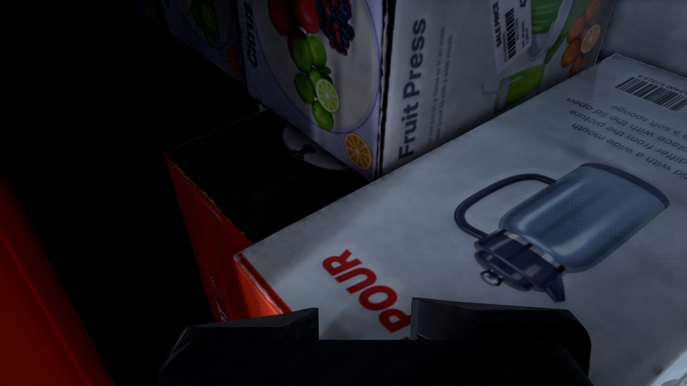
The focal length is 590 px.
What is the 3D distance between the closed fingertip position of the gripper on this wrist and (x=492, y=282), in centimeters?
4.9

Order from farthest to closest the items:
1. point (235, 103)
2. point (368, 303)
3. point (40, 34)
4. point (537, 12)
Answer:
point (235, 103)
point (40, 34)
point (537, 12)
point (368, 303)

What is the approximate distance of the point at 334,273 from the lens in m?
0.210

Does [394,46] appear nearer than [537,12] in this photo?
Yes

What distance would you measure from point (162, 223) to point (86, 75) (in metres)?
0.225

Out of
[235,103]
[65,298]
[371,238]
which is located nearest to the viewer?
[65,298]

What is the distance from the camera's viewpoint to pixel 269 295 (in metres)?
0.204

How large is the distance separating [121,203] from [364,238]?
22.34 inches

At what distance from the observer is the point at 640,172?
0.244 m

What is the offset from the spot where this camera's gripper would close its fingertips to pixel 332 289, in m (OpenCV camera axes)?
(-0.010, -0.007, 0.021)

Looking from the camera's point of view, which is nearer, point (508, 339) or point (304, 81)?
point (508, 339)

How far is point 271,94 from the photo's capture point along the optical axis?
305 mm

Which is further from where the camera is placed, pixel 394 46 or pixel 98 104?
pixel 98 104

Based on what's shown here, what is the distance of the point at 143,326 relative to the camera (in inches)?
19.48

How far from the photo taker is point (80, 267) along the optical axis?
546mm

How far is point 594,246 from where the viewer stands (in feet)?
0.696

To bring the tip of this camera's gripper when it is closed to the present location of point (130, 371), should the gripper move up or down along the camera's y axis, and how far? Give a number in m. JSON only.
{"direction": "down", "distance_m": 0.099}

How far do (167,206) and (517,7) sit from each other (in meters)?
0.594

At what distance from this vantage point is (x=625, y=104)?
28.5 centimetres

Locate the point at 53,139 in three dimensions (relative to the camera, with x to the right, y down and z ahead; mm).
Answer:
(-309, -57, 631)

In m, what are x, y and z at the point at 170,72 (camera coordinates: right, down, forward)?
(-0.198, -0.138, 0.677)

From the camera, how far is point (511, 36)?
270 millimetres

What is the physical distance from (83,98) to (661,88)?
55.1cm

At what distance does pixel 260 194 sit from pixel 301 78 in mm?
57

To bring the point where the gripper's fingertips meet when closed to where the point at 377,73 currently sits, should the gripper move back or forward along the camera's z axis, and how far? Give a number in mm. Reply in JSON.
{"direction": "forward", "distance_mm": 48}

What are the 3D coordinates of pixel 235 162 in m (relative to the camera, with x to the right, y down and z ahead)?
(-0.054, -0.015, 0.297)

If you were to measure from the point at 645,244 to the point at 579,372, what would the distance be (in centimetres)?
13.7
